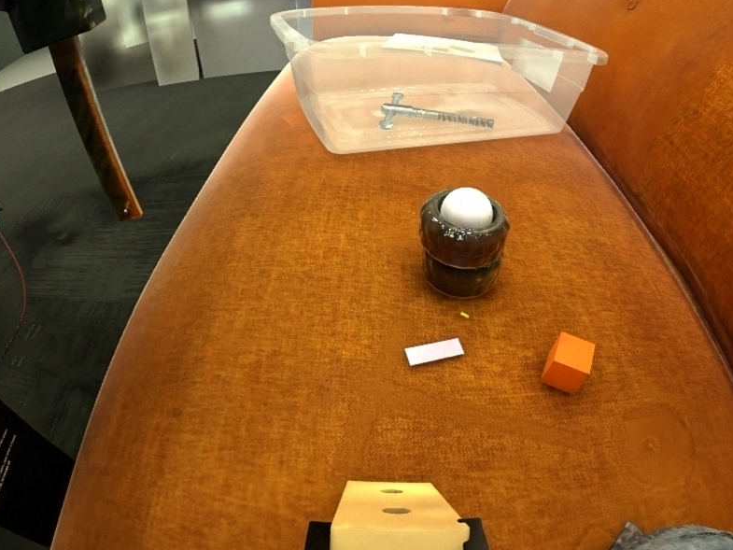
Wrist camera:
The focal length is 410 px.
I want to know how far the orange cube at [558, 373] is from the camera. Answer in centimeters.
Approximately 23.2 centimetres

Say which is nearer to the lens: pixel [153, 274] or pixel [552, 520].
Pixel [552, 520]

Which sits further from the lens, the clear plastic bin at [493, 85] or the white egg-shaped ball at [472, 207]?
The clear plastic bin

is the small white paper strip at [420, 357] more distant from the lens than the small wooden board at [401, 510]
Answer yes or no.
Yes

closer one? pixel [581, 439] / pixel [253, 222]
Pixel [581, 439]

Is pixel [534, 296] farther from the camera than the black hollow ring at [462, 241], or is it the other way around?
Pixel [534, 296]

